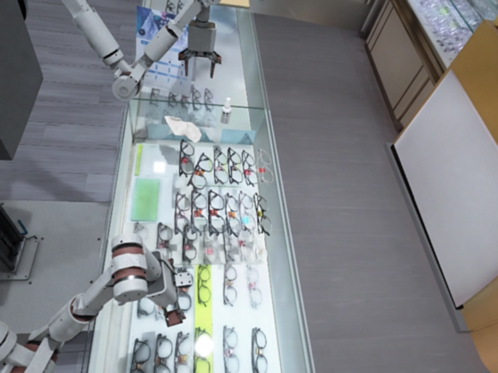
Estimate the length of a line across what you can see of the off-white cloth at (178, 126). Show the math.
Real span ≈ 13.7 cm
Edge pixels: (166, 122), (201, 135)
Span in pixels = √((201 - 166)² + (135 - 122)²) = 37 px
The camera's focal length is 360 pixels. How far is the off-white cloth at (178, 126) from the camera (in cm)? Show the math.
Depth = focal length × real span / span in pixels = 360 × 13.7 / 37 = 133.3 cm
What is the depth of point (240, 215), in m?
1.114
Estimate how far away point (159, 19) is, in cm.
120.6
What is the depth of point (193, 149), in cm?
123.3
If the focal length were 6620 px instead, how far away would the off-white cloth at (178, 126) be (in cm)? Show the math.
Depth = focal length × real span / span in pixels = 6620 × 13.7 / 37 = 2451.2 cm
